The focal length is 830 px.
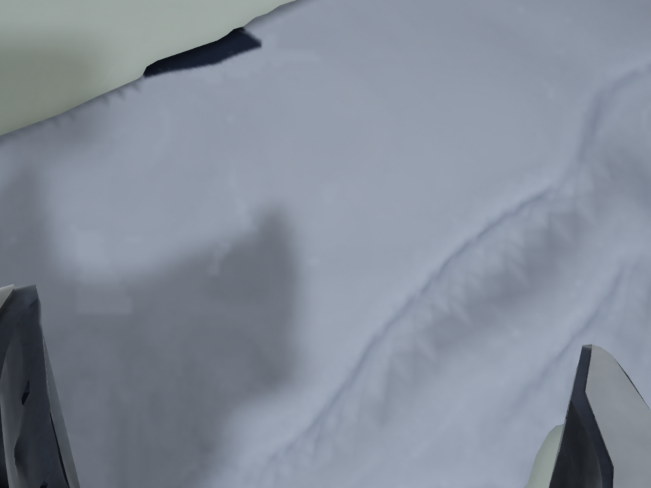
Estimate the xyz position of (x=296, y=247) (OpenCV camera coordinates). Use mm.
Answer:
(-12, 2, 339)

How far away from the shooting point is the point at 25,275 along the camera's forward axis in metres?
0.339

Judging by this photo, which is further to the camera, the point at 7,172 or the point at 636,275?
the point at 7,172

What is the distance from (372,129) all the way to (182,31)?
12.2 centimetres

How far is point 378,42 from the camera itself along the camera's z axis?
0.409 m

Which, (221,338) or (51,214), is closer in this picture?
(221,338)

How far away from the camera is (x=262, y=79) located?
1.309 ft

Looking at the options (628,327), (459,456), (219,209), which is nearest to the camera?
(459,456)

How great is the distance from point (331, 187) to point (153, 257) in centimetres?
8.0

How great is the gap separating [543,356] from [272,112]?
0.545 ft

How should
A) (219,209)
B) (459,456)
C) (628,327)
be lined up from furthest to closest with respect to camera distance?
(219,209) > (628,327) > (459,456)

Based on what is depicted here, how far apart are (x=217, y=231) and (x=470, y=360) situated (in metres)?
0.117

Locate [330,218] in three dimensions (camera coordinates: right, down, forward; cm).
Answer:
(0.2, -1.1, 34.7)

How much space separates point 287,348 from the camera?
12.32 inches

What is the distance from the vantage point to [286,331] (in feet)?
1.041

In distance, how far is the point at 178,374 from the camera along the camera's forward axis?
310 millimetres

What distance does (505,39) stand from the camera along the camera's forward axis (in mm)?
405

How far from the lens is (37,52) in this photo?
1.390 feet

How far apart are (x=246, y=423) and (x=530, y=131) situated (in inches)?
7.03

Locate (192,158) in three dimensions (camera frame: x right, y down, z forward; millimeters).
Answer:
(-59, -38, 372)

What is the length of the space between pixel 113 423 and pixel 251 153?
0.133 metres

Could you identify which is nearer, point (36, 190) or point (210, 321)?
point (210, 321)

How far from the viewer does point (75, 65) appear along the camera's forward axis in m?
0.417
